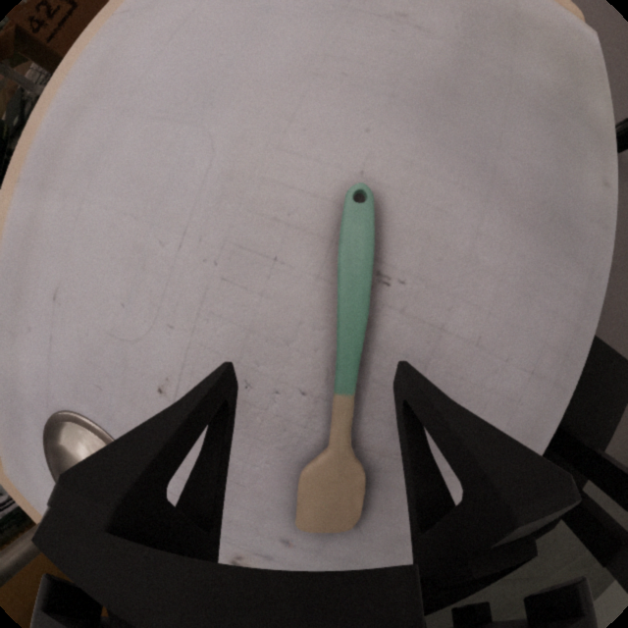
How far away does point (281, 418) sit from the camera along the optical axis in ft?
0.521

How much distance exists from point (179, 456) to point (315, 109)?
17.7 centimetres

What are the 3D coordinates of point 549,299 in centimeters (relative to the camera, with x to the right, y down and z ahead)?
(14.4, -0.9, 14.1)

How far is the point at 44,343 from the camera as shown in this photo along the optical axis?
0.562 feet

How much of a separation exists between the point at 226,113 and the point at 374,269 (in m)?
0.131

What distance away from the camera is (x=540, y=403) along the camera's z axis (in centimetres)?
14.7

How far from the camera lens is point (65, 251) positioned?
0.163 meters

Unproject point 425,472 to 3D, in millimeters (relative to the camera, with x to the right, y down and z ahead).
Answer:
(38, 54, 85)

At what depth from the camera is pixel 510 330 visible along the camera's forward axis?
0.476 ft

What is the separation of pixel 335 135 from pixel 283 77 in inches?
2.27

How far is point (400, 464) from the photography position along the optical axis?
157 mm

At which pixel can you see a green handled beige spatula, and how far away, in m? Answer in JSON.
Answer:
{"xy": [323, 512], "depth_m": 0.156}

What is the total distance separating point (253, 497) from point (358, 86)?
10.45 inches

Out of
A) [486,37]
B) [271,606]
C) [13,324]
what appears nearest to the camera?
[271,606]

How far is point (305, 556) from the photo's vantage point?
0.550 feet

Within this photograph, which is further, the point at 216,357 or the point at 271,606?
the point at 216,357

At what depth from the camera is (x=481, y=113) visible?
13.5cm

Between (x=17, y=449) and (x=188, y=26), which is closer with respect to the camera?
(x=188, y=26)
